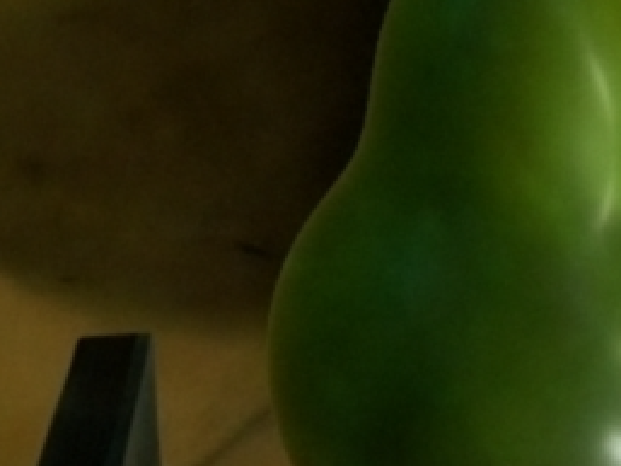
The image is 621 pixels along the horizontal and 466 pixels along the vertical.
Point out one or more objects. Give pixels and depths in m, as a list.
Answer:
- green avocado (547, 317): 0.190 m

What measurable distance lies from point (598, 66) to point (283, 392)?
59mm

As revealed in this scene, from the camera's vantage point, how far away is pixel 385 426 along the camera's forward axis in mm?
195

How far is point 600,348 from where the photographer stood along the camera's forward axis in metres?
0.19

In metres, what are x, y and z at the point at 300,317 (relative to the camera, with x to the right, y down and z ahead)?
(-0.001, 0.011, 0.206)

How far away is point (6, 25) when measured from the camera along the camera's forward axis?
0.720ft

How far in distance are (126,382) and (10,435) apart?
0.14 meters

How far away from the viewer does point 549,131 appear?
190 mm

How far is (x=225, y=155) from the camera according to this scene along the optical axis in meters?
0.23

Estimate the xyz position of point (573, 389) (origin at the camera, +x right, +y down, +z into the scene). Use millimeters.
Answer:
(31, 19, 190)

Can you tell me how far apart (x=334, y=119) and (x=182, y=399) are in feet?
0.21

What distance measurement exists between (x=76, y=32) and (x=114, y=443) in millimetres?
103

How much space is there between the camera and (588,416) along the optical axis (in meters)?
0.19

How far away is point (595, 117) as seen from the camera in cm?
19.1

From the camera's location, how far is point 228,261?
0.816 ft
